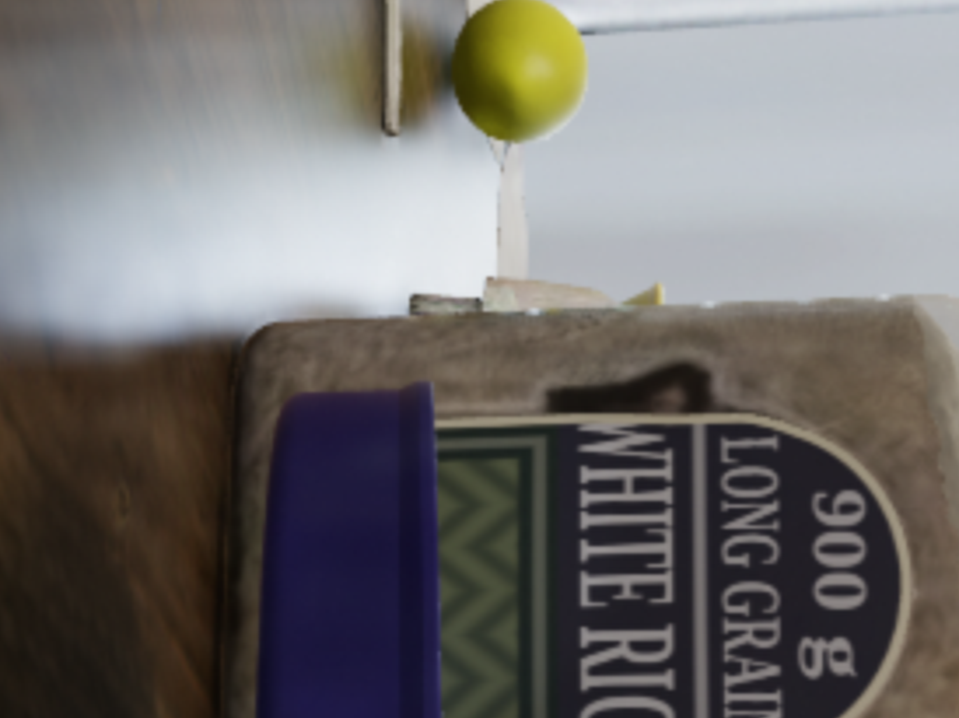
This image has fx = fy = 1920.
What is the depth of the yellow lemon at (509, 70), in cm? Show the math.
Physical size ≈ 4.2 cm
Opposite edges: (452, 70), (587, 70)
Size in the image = 587 − 452 = 135 px
Depth = focal length × physical size ÷ size in the image = 1920 × 4.2 ÷ 135 = 59.7 cm
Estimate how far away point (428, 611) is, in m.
0.166
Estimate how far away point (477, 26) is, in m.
0.600
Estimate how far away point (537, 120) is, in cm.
59.7
